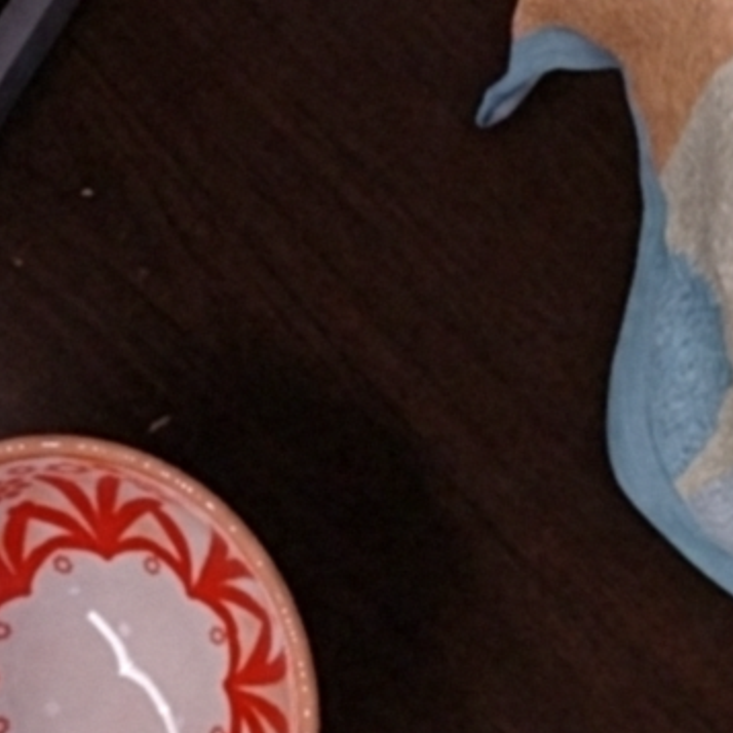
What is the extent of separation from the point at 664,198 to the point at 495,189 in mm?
49

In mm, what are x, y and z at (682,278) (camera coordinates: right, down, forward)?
(66, -19, 269)

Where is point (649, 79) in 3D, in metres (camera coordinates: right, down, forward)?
(0.058, -0.060, 0.257)

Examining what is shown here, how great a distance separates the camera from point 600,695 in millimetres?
296

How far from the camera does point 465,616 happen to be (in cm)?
30.1

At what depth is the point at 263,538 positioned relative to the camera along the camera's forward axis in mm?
308

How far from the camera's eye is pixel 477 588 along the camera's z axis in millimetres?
302

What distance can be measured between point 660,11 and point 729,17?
0.021 metres

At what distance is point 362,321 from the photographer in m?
0.311

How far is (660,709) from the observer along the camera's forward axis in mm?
295

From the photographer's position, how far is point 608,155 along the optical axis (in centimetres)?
30.9

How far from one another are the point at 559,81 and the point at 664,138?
2.33 inches

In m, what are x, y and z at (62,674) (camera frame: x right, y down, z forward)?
(-0.076, 0.077, 0.299)

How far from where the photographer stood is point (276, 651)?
10.78 inches

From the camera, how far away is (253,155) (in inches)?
12.56

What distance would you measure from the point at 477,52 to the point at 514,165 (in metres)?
0.032
